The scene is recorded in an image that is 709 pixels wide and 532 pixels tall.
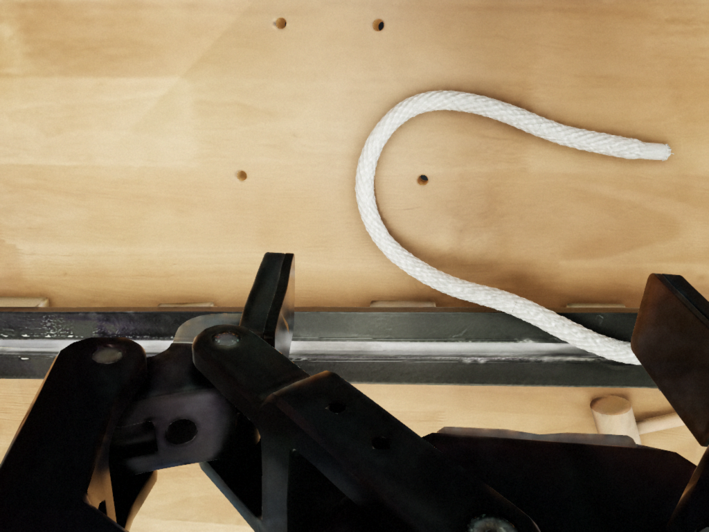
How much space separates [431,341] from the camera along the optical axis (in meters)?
0.55

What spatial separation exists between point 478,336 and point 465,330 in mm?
11

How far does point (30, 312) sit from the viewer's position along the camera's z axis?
0.59 meters

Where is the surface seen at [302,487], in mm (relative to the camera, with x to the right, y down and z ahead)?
(-8, 32, 96)

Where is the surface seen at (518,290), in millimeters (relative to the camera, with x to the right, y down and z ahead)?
(147, 22, 589)

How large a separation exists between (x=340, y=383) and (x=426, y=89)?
483 millimetres

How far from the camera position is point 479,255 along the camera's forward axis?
58.4 centimetres

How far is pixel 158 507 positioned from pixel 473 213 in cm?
45.9

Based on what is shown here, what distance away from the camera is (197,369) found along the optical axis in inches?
4.45

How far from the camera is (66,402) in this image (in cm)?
9.4

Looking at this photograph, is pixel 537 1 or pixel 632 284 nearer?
pixel 537 1

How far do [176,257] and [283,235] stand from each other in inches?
4.15

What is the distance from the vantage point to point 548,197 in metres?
0.56

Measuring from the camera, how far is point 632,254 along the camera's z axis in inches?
22.35

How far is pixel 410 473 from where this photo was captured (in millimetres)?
80

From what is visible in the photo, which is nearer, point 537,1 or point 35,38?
point 537,1

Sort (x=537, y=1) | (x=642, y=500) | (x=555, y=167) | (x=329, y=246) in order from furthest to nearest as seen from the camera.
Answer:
(x=329, y=246) > (x=555, y=167) > (x=537, y=1) > (x=642, y=500)

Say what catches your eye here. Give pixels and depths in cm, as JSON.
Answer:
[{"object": "white rope", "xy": [435, 280], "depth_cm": 54.7}]
